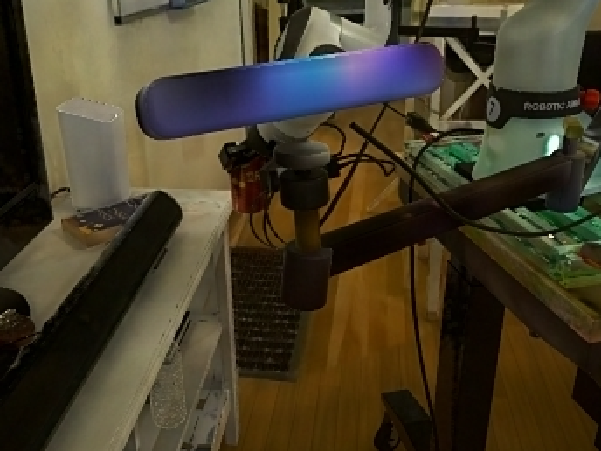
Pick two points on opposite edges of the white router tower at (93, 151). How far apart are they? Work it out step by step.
True span: about 11.6 cm
Endpoints: (64, 156), (125, 146)
Span in pixels = sqrt((125 - 64)^2 + (156 - 146)^2) = 62 px
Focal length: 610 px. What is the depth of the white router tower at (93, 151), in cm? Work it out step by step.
Distance = focal length * true span / span in pixels = 610 * 11.6 / 62 = 114.1 cm
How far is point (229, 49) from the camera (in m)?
2.935
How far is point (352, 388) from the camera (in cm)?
171.5
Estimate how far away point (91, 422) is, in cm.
68.1
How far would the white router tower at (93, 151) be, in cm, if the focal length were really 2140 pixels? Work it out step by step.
Distance = focal length * true span / span in pixels = 2140 * 11.6 / 62 = 400.4 cm
